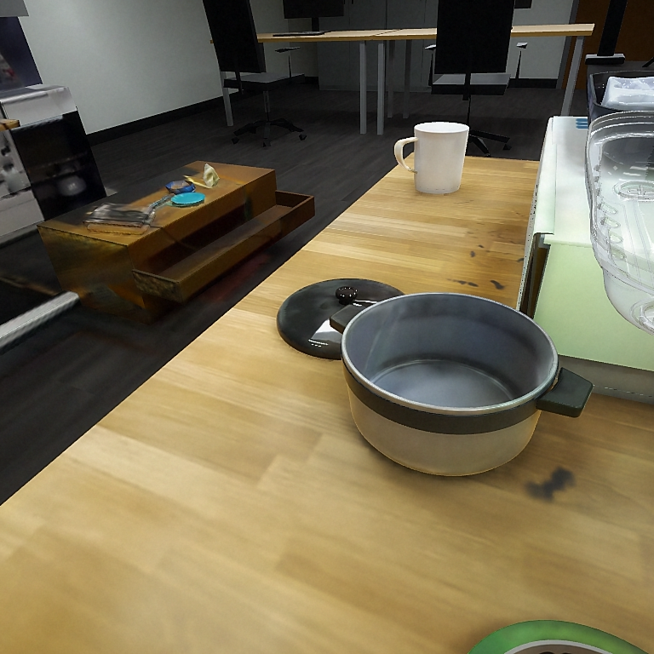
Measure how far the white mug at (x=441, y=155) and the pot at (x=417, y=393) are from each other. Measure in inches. 16.7 inches.
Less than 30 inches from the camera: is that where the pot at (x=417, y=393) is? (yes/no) Yes.
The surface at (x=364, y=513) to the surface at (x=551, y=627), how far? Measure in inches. 4.0 inches.
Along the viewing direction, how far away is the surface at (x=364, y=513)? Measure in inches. 10.3 inches.
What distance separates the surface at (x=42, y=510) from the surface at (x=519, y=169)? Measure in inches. 29.6 inches.
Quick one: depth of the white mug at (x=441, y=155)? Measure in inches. 25.3 inches.
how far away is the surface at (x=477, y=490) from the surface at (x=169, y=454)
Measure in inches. 7.4 inches.
